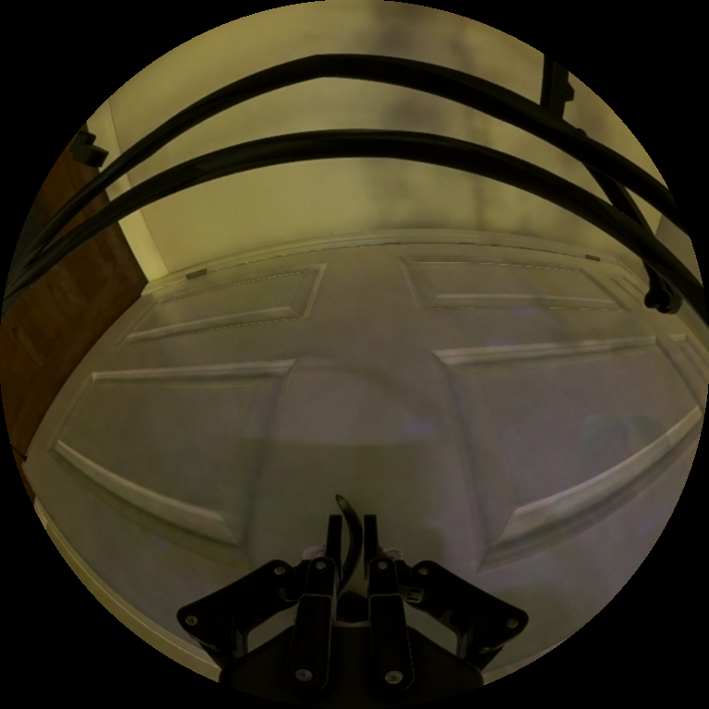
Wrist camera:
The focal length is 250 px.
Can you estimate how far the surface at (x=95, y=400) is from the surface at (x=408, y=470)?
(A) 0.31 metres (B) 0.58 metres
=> (B) 0.58 metres
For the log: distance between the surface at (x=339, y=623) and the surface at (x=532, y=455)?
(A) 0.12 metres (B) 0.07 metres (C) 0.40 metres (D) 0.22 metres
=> (D) 0.22 metres
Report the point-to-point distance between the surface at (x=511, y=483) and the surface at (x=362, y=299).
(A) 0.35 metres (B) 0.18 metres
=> (A) 0.35 metres
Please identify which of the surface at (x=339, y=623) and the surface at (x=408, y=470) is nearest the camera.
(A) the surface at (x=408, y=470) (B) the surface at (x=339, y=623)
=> (B) the surface at (x=339, y=623)
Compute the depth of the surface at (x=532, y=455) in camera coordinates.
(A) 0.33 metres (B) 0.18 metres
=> (B) 0.18 metres
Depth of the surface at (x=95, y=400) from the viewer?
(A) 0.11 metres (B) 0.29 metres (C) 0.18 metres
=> (B) 0.29 metres
